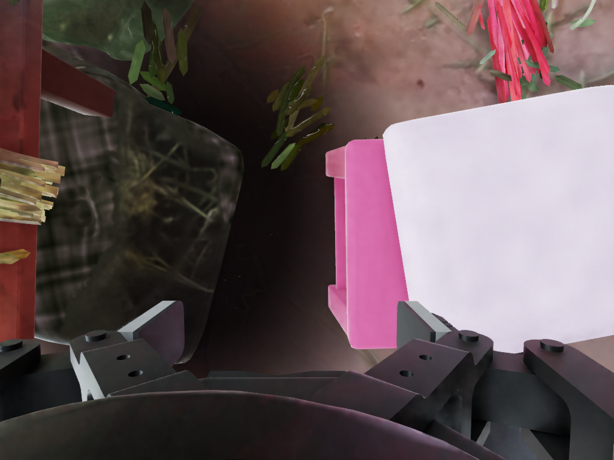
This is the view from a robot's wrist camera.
* **TCP delta to pixel <513, 453>:** Right 252mm, down 246mm, forward 251mm.
* **TCP delta to pixel <392, 221>:** Right 96mm, up 30mm, forward 221mm.
* **TCP delta to pixel <371, 336>:** Right 76mm, down 93mm, forward 223mm.
